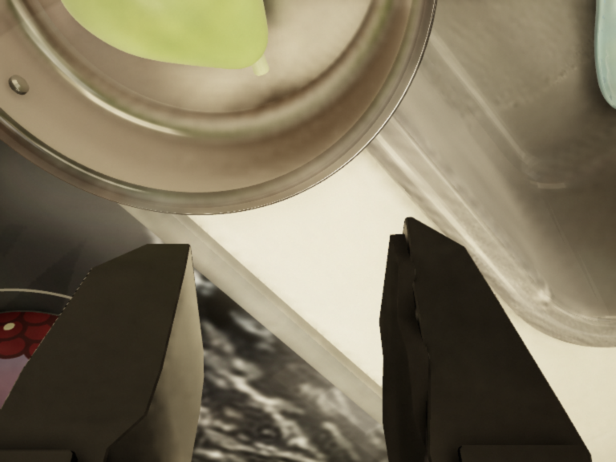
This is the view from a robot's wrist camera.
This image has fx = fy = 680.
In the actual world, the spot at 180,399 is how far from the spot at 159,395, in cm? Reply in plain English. Between the spot at 180,399 and the spot at 159,395, the distance is 1.1 cm.
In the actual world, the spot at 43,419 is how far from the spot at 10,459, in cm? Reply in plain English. Between the spot at 43,419 and the spot at 10,459, the distance is 0.6 cm.
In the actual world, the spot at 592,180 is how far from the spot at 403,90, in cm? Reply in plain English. Between the spot at 592,180 and the spot at 403,90, the distance is 14.7 cm.
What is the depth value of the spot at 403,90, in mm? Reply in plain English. The camera sees the spot at 403,90 at a depth of 121 mm.
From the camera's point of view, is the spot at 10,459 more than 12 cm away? No.
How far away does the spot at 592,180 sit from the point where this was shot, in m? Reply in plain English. The spot at 592,180 is at a depth of 0.242 m.
